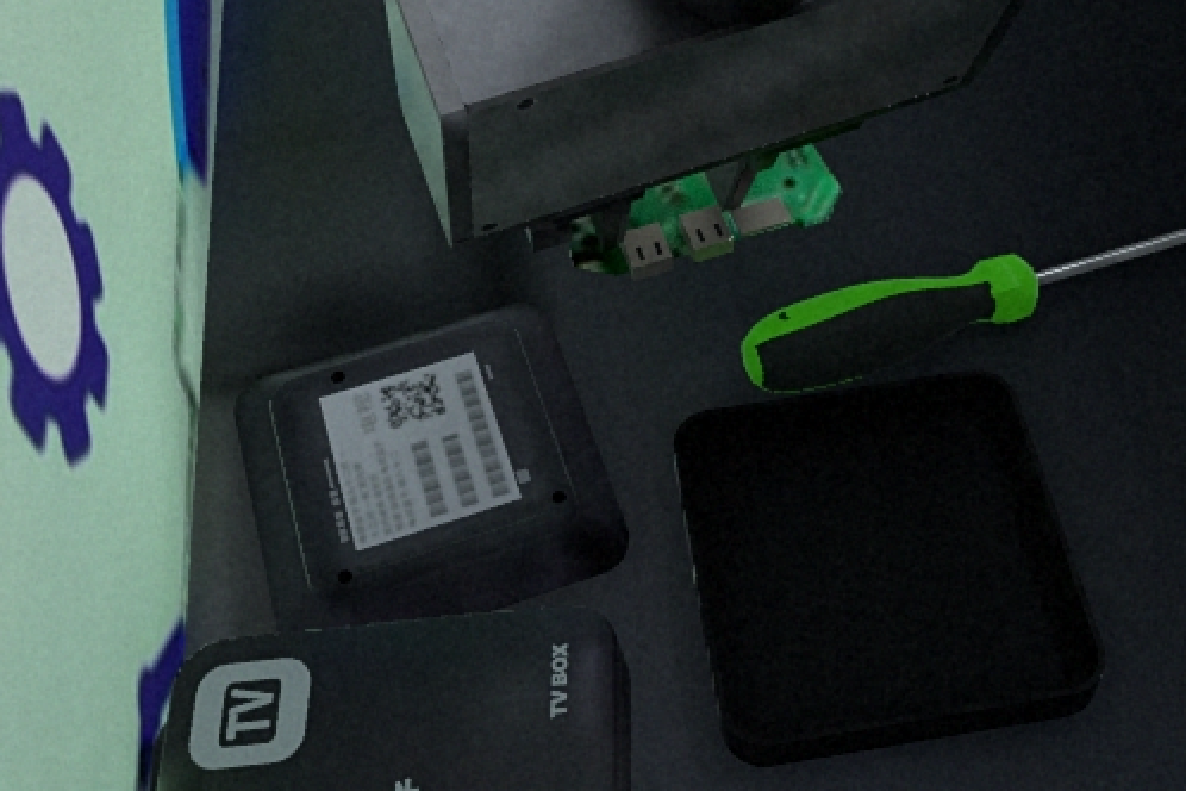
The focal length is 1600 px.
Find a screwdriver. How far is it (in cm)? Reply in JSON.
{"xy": [784, 346], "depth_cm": 51.0}
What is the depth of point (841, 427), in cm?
51.8
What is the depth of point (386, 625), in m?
0.404
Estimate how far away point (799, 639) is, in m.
0.471
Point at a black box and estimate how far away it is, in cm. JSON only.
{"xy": [420, 527], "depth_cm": 48.5}
